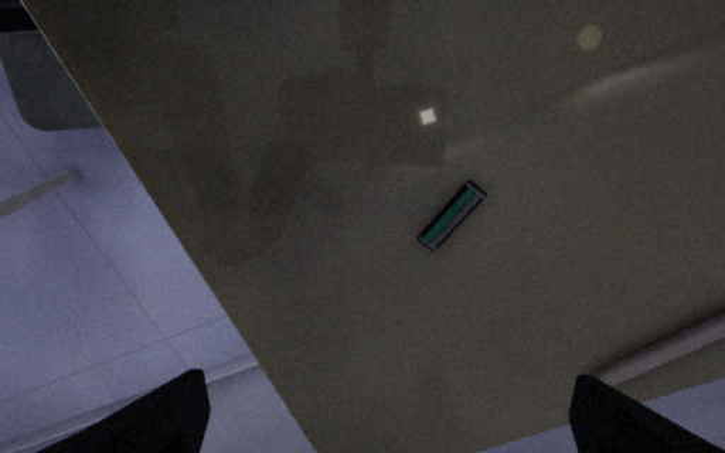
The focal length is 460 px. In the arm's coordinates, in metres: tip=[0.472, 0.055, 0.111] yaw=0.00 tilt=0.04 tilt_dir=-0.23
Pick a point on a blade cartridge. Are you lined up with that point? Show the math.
Blade cartridge: at (446, 221)
Going straight down, the gripper lands at: (375, 211)
Gap right in the image: about 0.034 m
Gap up in the image: about -0.005 m
Image right, in the arm's axes = (cos(yaw), sin(yaw)) = (cos(0.00), sin(0.00)) = (1.000, 0.000)
Image up, in the arm's axes = (-sin(yaw), cos(yaw)) = (0.000, 1.000)
Move = gap right * image right + gap up * image up = 0.034 * (1.000, 0.000) + (-0.005) * (0.000, 1.000) = (0.034, -0.005) m
Target = tip + move = (0.472, 0.055) + (0.034, -0.005) = (0.506, 0.050) m
Length of the move = sqrt(0.034^2 + (-0.005)^2) = 0.034 m
Lined up (within 0.02 m)? 0.034 >= 0.02, so no
